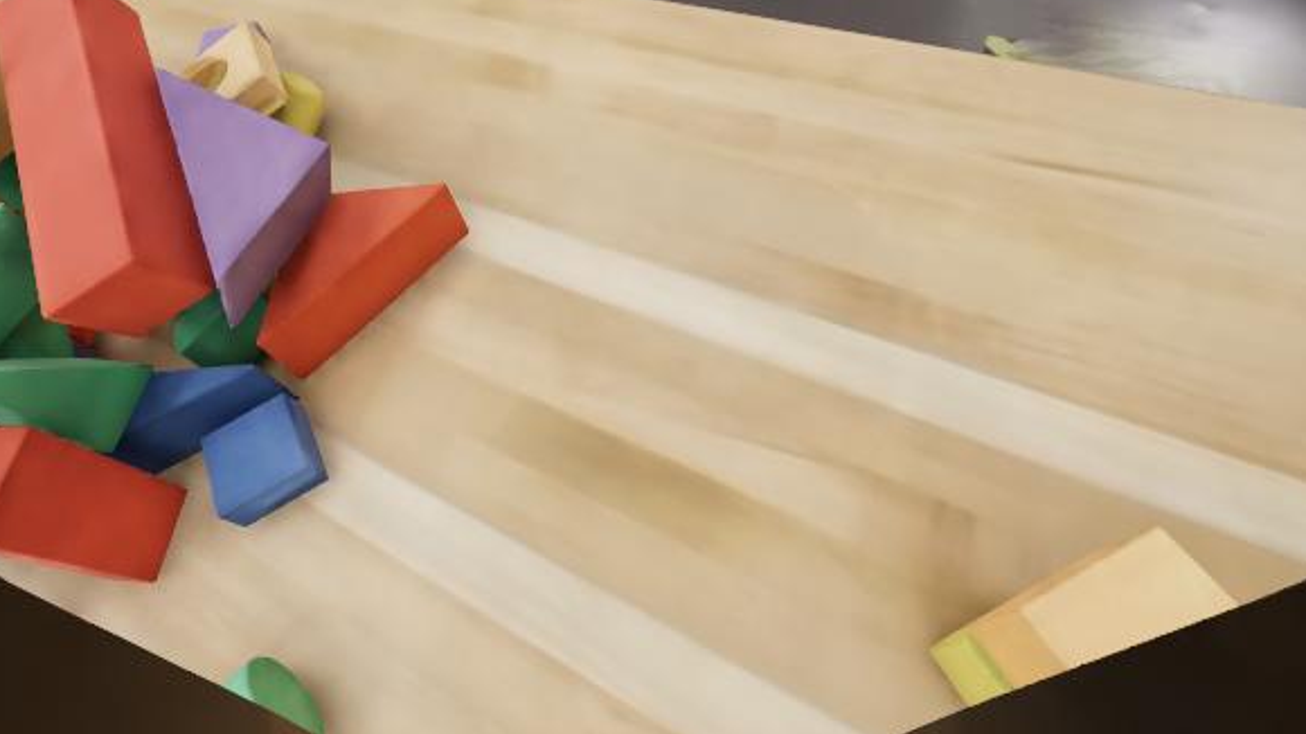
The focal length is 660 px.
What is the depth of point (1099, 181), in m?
0.280
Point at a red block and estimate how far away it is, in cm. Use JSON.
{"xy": [95, 505], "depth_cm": 23.8}
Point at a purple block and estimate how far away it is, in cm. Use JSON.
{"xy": [233, 197], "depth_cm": 24.9}
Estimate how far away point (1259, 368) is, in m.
0.231
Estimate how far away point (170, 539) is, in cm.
26.9
